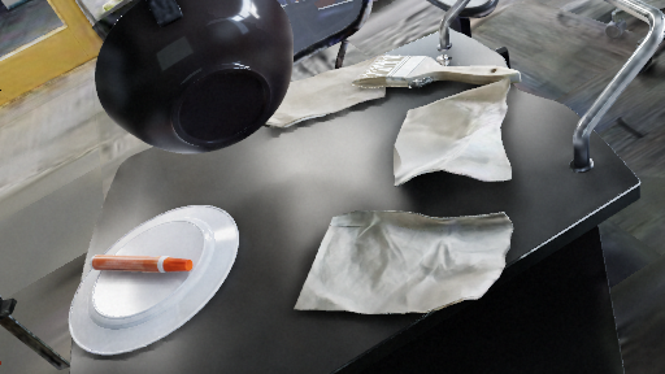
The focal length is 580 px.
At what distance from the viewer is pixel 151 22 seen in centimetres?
48.2

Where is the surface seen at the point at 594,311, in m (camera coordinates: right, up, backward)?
(0.255, -0.121, -0.562)

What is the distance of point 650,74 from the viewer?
1646mm

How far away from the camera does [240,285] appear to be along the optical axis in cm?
52.7

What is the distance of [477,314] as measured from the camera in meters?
0.512

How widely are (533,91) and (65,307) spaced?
5.356 ft

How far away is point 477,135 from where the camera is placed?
1.752ft

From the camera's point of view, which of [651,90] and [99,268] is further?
[651,90]

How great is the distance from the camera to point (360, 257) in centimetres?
49.3

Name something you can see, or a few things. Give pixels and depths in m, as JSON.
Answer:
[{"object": "white plate", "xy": [134, 303], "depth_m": 0.544}, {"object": "beige paper", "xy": [469, 131], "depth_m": 0.561}, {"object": "bowl", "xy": [194, 74], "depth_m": 0.499}, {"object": "paint brush", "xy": [404, 66], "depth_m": 0.682}, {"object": "orange marker", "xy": [135, 265], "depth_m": 0.566}]

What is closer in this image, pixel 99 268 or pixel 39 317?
pixel 99 268

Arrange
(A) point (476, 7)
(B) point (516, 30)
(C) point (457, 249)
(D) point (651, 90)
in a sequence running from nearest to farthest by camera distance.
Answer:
(C) point (457, 249)
(A) point (476, 7)
(D) point (651, 90)
(B) point (516, 30)

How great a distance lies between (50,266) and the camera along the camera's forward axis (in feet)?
6.803

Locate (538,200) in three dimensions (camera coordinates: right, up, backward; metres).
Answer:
(0.168, -0.011, -0.470)

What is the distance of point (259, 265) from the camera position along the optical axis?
537 mm

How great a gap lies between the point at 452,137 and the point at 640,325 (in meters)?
0.788

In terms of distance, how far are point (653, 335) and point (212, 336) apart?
3.080 feet

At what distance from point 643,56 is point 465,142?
0.161 meters
